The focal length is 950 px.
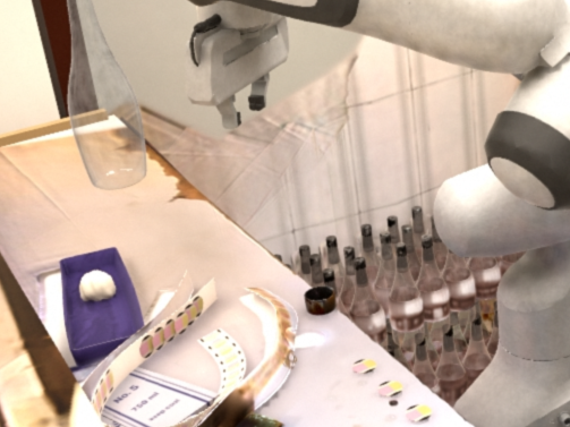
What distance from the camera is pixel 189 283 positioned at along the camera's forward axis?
3.465ft

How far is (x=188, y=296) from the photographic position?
41.17 inches

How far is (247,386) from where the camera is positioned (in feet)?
2.764

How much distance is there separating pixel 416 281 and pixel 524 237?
5.594 feet

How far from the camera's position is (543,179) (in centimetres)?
76.7

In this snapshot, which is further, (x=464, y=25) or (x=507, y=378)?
(x=507, y=378)

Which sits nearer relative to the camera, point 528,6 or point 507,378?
point 528,6

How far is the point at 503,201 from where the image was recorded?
1038 millimetres

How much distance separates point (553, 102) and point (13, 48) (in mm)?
1096

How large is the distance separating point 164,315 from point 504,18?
0.457 m

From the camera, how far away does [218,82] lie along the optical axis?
107.1 centimetres

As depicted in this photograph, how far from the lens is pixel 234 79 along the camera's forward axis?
1.104 m

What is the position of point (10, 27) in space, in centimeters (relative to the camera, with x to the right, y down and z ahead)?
(-44.5, -30.4, 160.7)

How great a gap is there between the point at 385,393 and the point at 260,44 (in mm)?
500

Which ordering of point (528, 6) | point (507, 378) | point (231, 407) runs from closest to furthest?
point (528, 6), point (231, 407), point (507, 378)

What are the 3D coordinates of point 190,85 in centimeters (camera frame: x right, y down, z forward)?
(-10.3, -14.2, 107.3)

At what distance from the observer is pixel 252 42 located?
1139 millimetres

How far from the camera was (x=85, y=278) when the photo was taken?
106.5cm

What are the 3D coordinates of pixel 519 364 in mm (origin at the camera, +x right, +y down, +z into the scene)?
(294, 189, 1178)

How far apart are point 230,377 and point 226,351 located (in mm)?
48

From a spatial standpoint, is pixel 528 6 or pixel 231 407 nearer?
pixel 528 6

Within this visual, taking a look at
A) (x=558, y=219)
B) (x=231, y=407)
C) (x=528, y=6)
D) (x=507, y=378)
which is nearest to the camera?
(x=528, y=6)

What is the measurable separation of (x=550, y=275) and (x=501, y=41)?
45.5 centimetres
